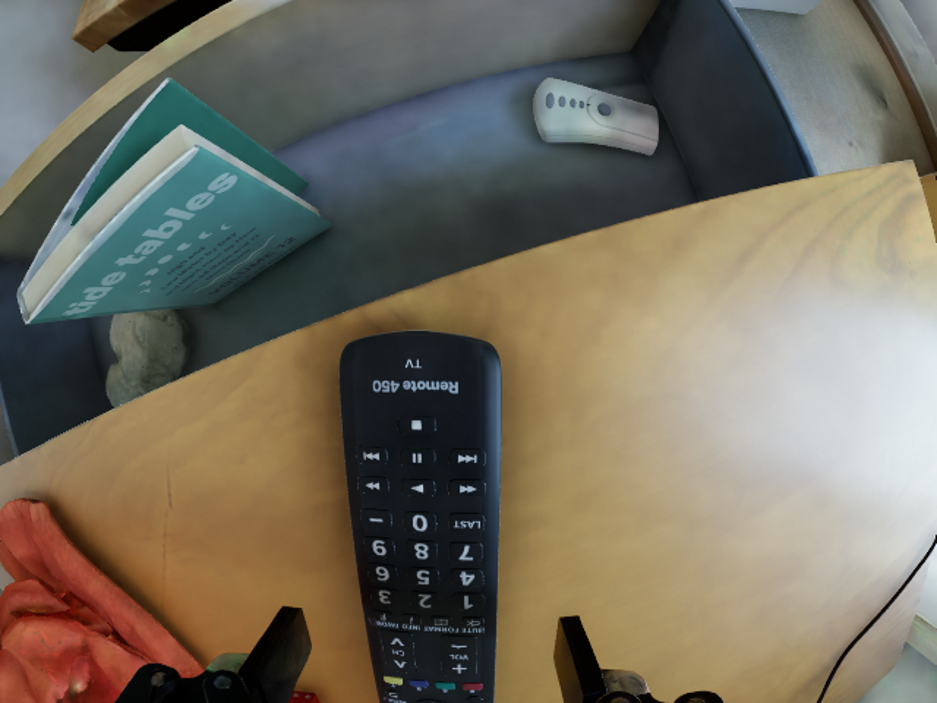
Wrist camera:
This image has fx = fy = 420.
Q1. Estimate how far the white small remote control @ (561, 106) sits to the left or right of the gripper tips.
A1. 9.8 cm right

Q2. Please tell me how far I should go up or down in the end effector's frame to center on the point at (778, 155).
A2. 23.7 cm up

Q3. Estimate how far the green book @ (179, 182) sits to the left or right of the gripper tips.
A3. 12.0 cm left

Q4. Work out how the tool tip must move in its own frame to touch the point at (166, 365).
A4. 27.8 cm left, 6.8 cm up and 20.6 cm forward

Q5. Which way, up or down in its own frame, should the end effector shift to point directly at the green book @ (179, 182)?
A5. up

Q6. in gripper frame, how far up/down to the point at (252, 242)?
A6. 16.8 cm up

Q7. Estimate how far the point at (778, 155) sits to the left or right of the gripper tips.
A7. 25.0 cm right

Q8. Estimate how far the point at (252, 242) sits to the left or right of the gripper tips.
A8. 15.2 cm left

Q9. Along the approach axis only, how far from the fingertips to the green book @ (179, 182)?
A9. approximately 3.2 cm

